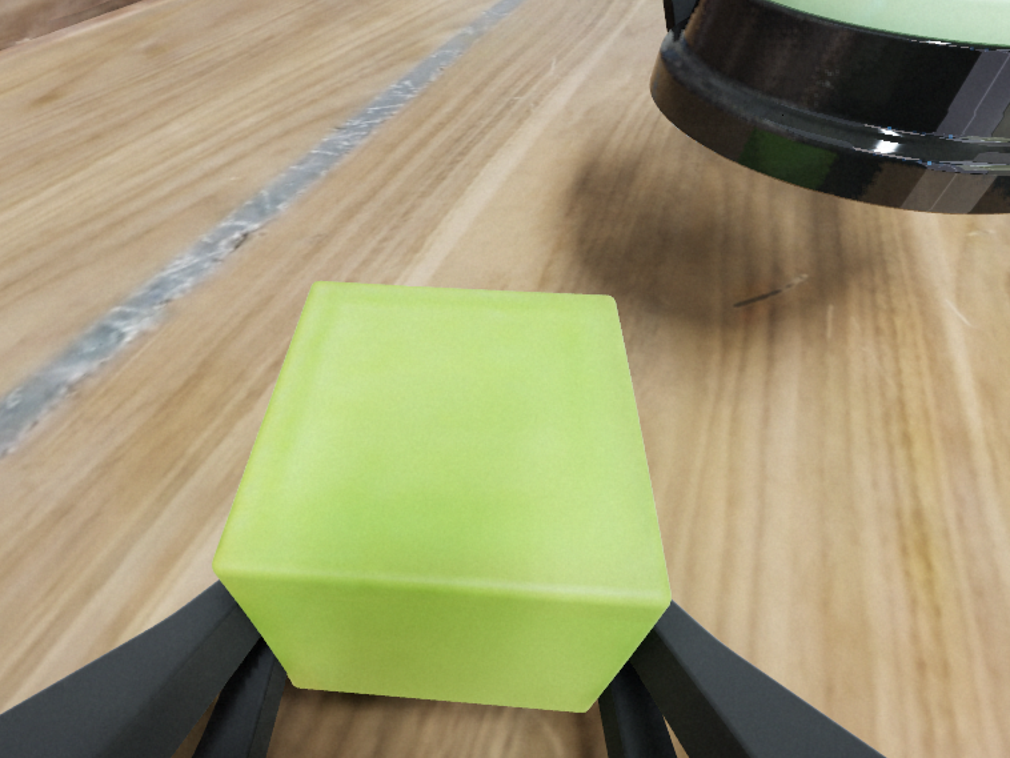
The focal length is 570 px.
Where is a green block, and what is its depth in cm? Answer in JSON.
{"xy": [485, 426], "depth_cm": 8.2}
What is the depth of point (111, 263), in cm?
21.6
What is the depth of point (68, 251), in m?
0.22
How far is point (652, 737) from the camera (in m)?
0.09
